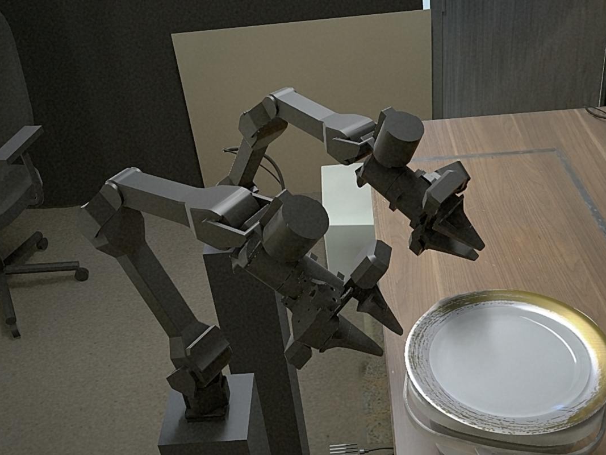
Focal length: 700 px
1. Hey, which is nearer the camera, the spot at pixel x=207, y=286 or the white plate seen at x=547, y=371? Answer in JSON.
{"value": "white plate seen at x=547, y=371"}
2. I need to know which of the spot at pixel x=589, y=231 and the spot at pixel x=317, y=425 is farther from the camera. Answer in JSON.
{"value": "spot at pixel x=317, y=425"}
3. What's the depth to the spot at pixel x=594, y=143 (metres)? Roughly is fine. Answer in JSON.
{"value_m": 1.7}
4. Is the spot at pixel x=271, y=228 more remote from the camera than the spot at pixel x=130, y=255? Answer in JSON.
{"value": false}
